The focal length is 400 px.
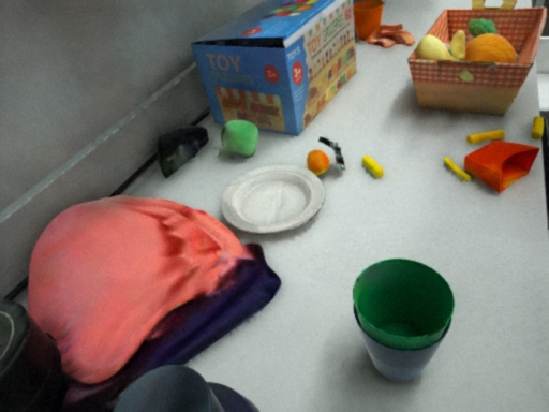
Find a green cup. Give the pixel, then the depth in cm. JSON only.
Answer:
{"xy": [397, 289], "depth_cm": 37.1}

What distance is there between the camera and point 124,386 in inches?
15.05

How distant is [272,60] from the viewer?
648 millimetres

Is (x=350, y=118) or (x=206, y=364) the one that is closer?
(x=206, y=364)

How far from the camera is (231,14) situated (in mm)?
914

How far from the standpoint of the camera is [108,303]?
0.44 m

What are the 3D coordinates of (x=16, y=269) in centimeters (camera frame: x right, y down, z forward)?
(-34.1, 8.4, 52.3)

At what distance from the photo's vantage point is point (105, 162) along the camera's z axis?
62.9 centimetres

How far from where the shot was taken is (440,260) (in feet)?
1.52

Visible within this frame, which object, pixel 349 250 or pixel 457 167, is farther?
pixel 457 167

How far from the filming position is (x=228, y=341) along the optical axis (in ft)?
1.41

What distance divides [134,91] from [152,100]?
3.4 cm

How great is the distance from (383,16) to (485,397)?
3.561 ft

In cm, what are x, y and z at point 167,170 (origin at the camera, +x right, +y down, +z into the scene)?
(-18.4, -6.2, 68.3)

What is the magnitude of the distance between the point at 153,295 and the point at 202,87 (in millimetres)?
519

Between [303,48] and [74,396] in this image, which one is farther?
[303,48]

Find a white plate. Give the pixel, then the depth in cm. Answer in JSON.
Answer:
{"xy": [246, 200], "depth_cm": 60.6}

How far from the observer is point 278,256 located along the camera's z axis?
1.673 ft

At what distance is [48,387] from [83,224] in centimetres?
20.1

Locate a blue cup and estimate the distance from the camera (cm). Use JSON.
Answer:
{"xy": [395, 363], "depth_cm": 33.0}

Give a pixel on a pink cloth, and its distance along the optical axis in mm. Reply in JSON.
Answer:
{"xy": [98, 295], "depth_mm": 444}
